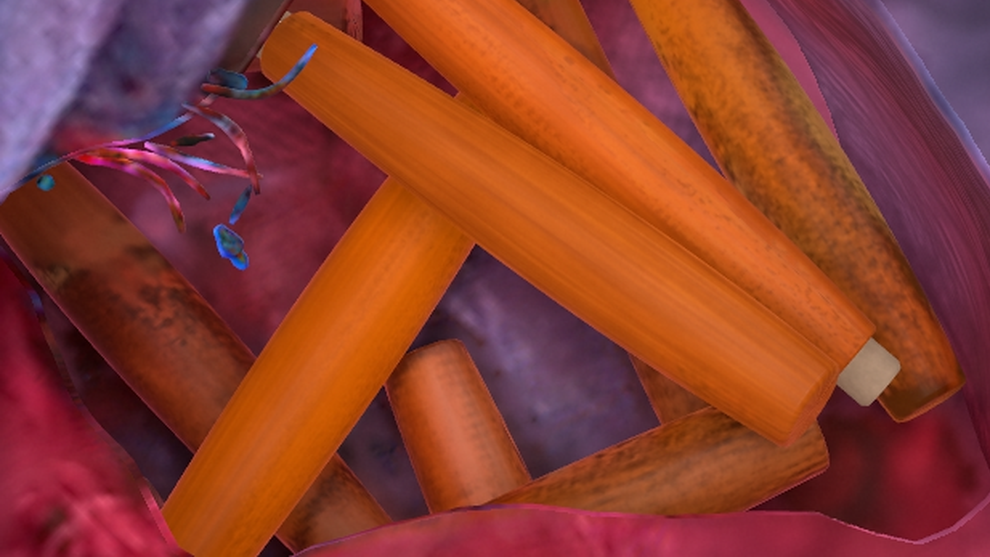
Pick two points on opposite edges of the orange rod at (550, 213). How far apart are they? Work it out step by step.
Actual span ≈ 2.7 cm
Opposite edges: (513, 269), (577, 176)
Apparent span = √((577 - 513)² + (269 - 176)²) = 113 px
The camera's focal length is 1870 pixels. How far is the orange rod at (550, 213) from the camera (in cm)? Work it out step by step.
Distance = focal length · actual span / apparent span = 1870 · 2.7 / 113 = 44.7 cm
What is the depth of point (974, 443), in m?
0.48
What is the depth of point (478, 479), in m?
0.46
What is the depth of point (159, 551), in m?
0.33
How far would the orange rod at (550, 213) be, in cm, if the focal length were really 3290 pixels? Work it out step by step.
Distance = focal length · actual span / apparent span = 3290 · 2.7 / 113 = 78.6 cm
